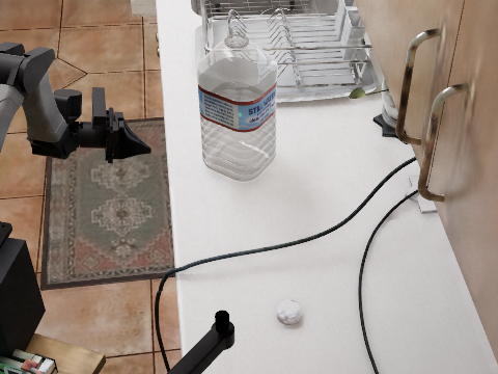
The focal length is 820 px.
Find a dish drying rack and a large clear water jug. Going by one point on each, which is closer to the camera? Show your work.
Dish drying rack: at (296, 70), depth ~ 184.2 cm
Large clear water jug: at (244, 149), depth ~ 157.3 cm
Compare the depths: 157.3 < 184.2
Closer: large clear water jug
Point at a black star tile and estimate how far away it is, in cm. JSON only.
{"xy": [390, 132], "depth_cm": 177.4}
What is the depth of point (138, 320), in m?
2.546
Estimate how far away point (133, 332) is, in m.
2.511
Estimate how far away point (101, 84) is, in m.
3.395
